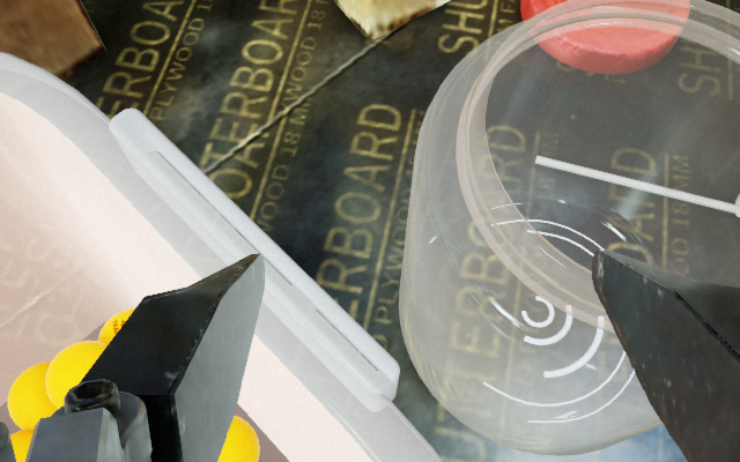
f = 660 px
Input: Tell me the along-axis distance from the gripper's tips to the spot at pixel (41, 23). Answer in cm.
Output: 35.3
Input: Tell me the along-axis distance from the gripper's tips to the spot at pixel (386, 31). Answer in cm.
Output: 42.2
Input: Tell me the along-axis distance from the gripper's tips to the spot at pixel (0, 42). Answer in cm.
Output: 33.4
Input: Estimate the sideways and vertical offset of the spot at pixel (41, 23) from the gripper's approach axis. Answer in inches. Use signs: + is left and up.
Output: [9.6, 1.2]
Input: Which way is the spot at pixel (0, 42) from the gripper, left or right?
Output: left
